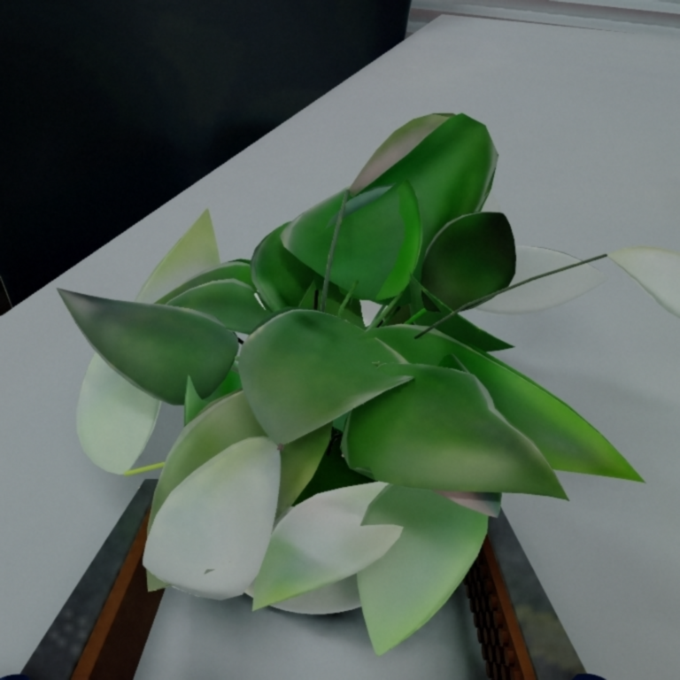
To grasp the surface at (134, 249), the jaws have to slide left.
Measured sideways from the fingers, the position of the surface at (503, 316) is 3 inches to the right.
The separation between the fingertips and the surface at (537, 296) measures 3 inches.
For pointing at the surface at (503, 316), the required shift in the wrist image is up.
